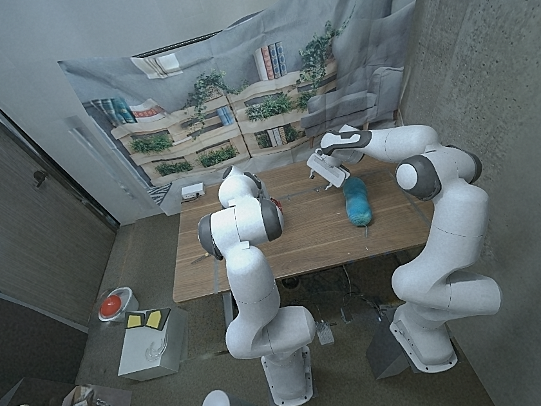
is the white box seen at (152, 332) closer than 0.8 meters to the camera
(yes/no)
No.
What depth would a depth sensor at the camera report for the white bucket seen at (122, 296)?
2.14 meters.
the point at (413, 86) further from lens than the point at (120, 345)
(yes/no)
No.
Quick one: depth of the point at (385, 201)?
1.37 meters.
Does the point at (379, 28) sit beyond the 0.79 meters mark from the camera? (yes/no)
Yes.
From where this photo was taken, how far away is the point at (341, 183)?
1.14 meters.
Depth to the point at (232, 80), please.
1.20 meters.
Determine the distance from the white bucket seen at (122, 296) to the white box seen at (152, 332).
0.61 meters.
